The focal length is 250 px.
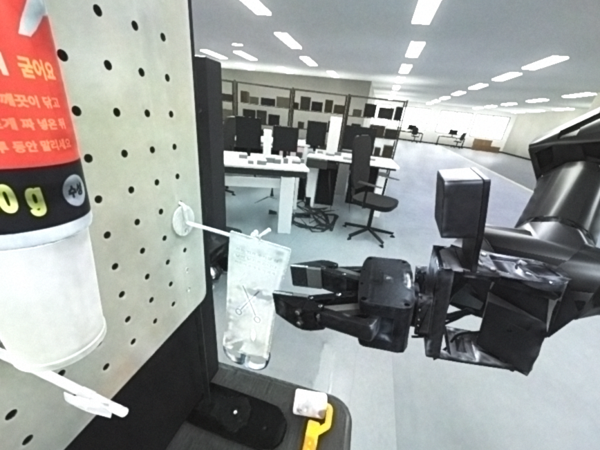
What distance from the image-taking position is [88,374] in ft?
0.668

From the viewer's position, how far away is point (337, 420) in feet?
1.538

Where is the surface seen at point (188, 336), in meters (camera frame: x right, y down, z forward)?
(-0.180, 0.183, 0.404)

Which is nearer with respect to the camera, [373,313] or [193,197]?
[373,313]

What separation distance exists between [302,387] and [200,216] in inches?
16.95

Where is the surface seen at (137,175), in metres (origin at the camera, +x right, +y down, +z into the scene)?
(-0.137, -0.040, 0.219)

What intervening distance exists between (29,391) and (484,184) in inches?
12.88

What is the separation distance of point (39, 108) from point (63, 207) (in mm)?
28

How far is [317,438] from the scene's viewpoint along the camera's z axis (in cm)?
42.9

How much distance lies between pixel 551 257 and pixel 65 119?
0.362m

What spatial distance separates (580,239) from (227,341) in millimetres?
421

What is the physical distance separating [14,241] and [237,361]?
0.343 metres

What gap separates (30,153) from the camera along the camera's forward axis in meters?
0.073

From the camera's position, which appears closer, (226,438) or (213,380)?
(226,438)

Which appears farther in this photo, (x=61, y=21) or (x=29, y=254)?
(x=61, y=21)

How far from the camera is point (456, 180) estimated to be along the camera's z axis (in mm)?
174

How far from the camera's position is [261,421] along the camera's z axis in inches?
17.78

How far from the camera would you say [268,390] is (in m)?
0.510

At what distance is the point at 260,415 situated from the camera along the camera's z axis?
46.1 centimetres

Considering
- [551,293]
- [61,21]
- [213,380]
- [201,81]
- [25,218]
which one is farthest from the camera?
[201,81]

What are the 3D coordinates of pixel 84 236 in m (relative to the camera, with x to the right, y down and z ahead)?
(-0.078, 0.005, 0.093)

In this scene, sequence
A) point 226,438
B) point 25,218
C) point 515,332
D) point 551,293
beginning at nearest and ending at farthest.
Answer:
1. point 25,218
2. point 551,293
3. point 515,332
4. point 226,438

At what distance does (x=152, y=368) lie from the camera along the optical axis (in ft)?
1.102
